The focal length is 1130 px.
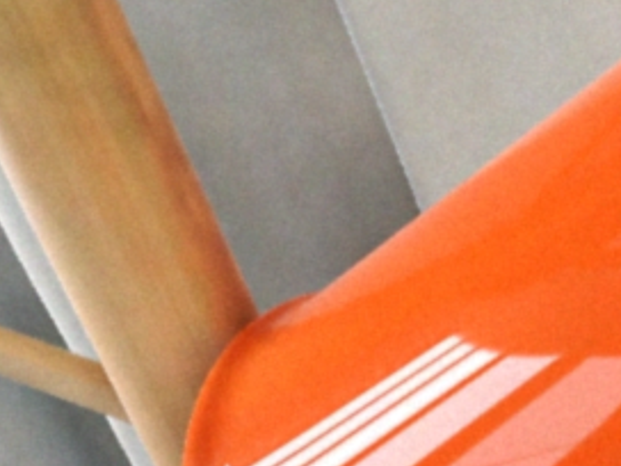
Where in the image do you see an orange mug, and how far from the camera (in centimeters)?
(597, 375), 8.5 centimeters

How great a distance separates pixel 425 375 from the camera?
3.89 inches

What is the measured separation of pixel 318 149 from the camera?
0.336 meters

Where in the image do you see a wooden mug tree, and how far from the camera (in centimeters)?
(103,113), 13.1 centimeters

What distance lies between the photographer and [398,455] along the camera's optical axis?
3.92 inches

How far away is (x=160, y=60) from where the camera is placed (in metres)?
0.312

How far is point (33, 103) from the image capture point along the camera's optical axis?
129 mm

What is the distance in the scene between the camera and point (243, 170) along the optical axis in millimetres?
327

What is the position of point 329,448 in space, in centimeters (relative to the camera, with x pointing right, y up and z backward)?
(0.2, -2.1, -10.7)

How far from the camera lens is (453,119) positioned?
25.0 centimetres

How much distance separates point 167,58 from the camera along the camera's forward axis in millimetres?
313
